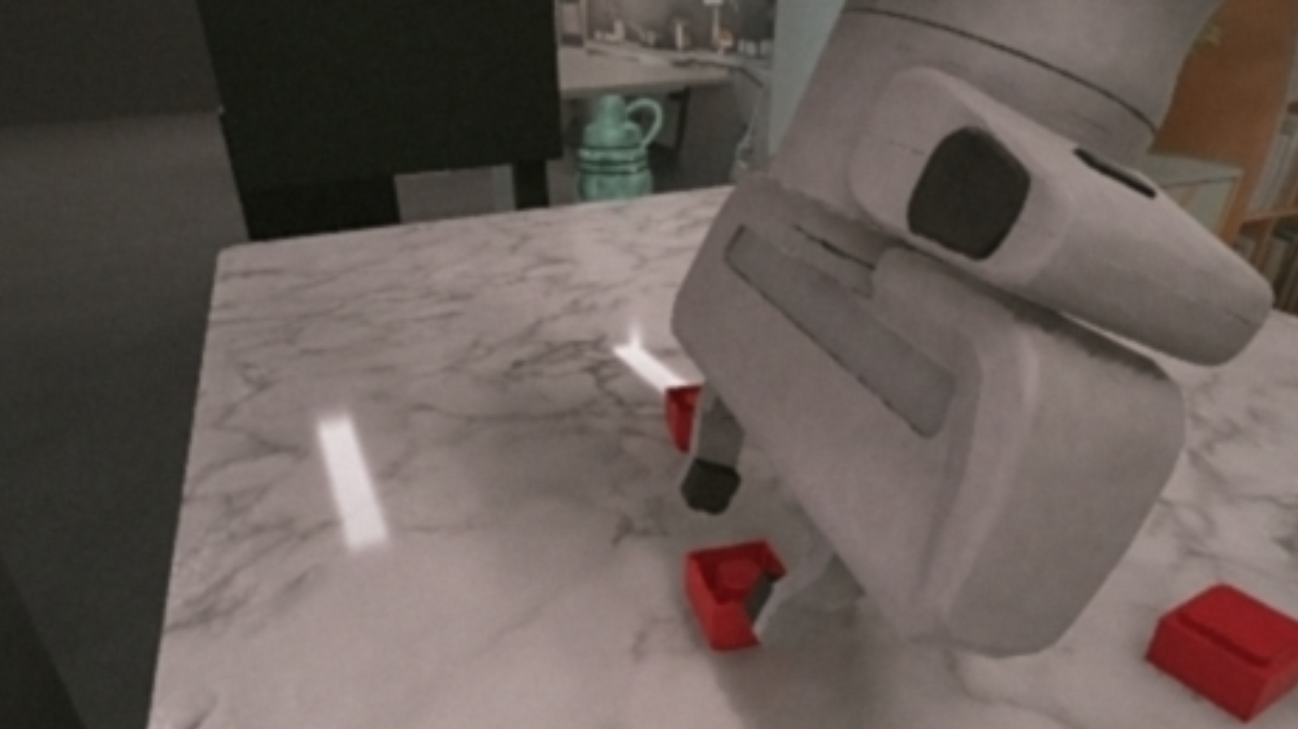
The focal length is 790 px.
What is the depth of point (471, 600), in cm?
30.8
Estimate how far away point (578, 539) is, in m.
0.34
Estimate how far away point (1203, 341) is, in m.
0.16
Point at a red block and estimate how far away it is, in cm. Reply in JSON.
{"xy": [1262, 660], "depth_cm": 23.9}
